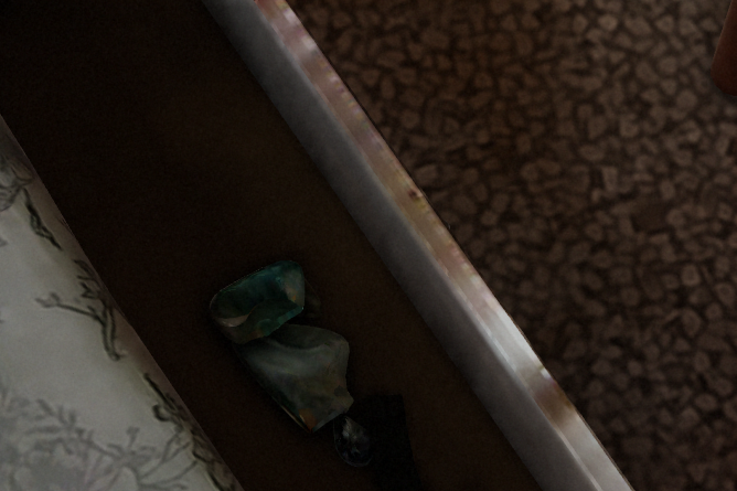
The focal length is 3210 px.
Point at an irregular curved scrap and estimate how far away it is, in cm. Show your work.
Position in the image: (300, 388)
Edges: (270, 395), (333, 332)
Span in pixels = sqrt((333 - 270)^2 + (395 - 332)^2) = 89 px
Physical span: about 5.9 cm
Depth = focal length * physical span / span in pixels = 3210 * 5.9 / 89 = 212.8 cm
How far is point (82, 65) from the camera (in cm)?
211.3
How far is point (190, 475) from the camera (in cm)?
179.6
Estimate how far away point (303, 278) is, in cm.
205.0
